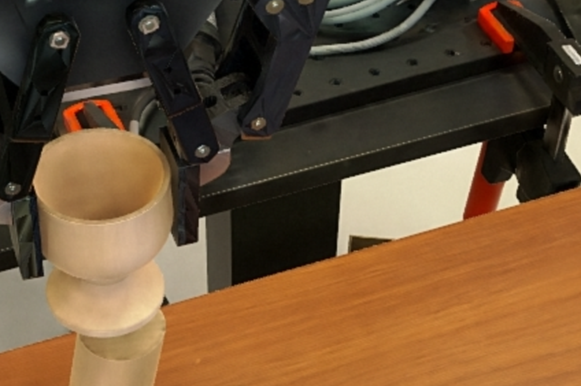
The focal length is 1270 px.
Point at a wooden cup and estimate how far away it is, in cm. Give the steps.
Location: (99, 260)
Edge pixels: (98, 128), (113, 336)
Apparent size = √((113 - 98)² + (336 - 128)²) = 209 px
Physical size ≈ 7.0 cm
Distance = focal length · physical size / apparent size = 1270 · 7.0 / 209 = 42.5 cm
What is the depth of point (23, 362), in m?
0.572
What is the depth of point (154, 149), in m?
0.416
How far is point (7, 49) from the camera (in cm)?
35.2
